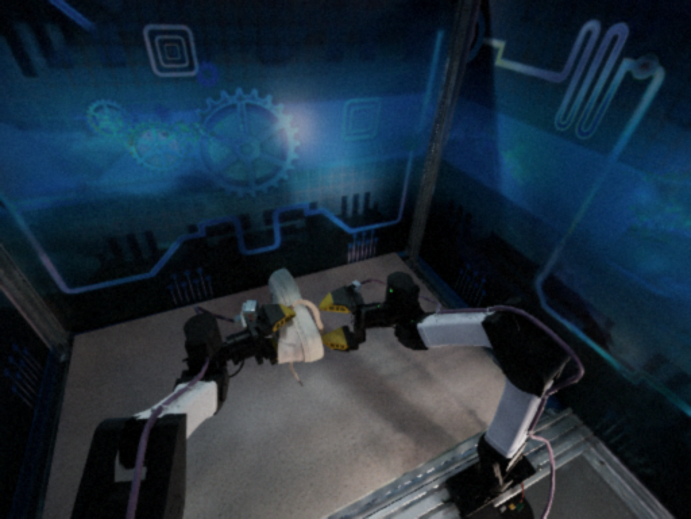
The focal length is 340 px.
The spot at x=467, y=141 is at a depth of 101.3 centimeters.
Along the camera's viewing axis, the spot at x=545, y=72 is 75.8 centimeters out.
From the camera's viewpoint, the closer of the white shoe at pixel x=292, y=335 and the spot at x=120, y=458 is the spot at x=120, y=458.
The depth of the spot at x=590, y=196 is 73.1 centimeters.
